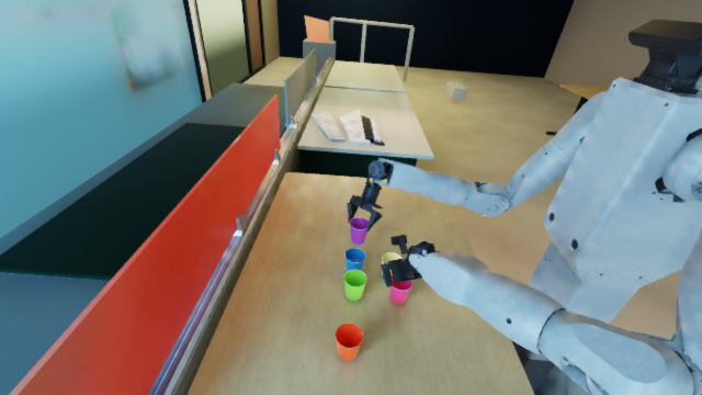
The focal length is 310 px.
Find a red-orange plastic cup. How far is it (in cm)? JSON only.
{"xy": [346, 333], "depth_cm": 89.7}
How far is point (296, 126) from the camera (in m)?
2.176
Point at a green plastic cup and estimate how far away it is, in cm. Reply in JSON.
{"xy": [352, 290], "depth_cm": 100.5}
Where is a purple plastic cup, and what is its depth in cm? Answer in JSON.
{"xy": [359, 225], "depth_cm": 119.1}
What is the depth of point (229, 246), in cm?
114.4
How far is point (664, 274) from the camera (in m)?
0.812
